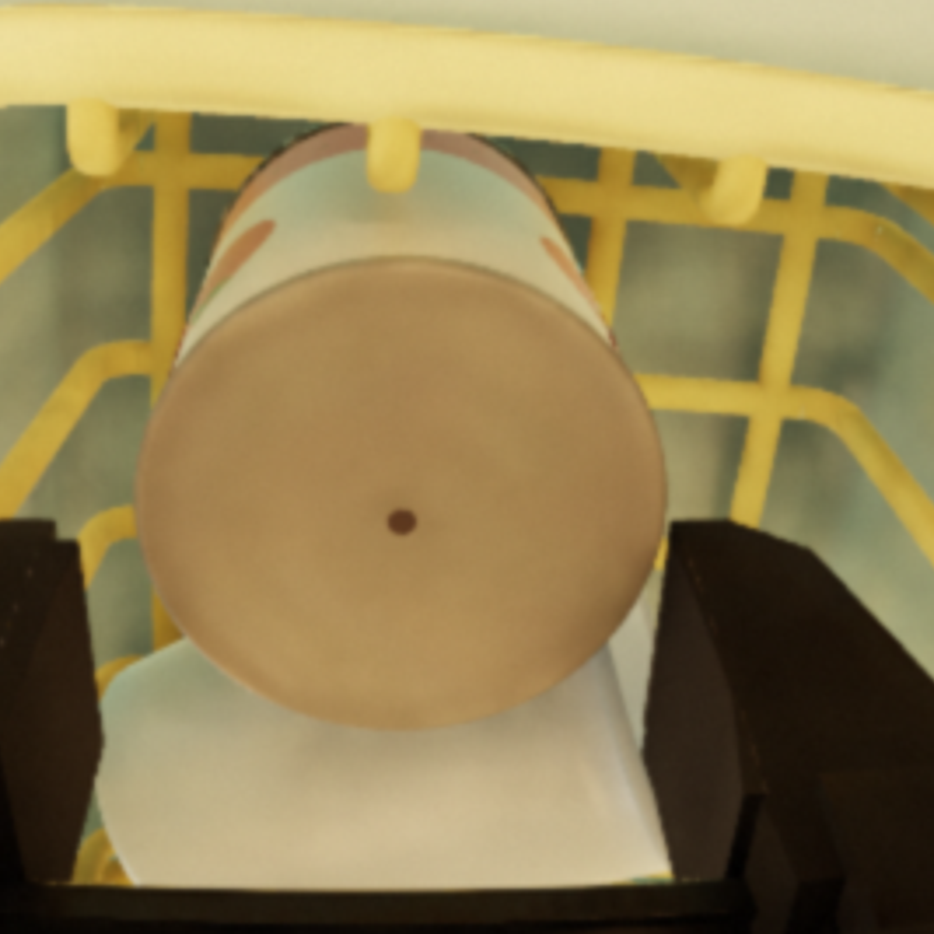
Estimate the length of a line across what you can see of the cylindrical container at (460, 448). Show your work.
Real size: about 4.4 cm
Edge pixels: (178, 348), (664, 521)
Size in pixels = sqrt((664 - 178)^2 + (521 - 348)^2) = 516 px
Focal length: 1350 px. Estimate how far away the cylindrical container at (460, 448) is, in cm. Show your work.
Depth = focal length * real size / size in pixels = 1350 * 4.4 / 516 = 11.5 cm
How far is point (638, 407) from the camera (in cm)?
10.9
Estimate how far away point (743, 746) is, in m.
0.088
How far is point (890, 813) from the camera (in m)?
0.079
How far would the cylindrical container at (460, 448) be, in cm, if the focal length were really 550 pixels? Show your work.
Depth = focal length * real size / size in pixels = 550 * 4.4 / 516 = 4.7 cm
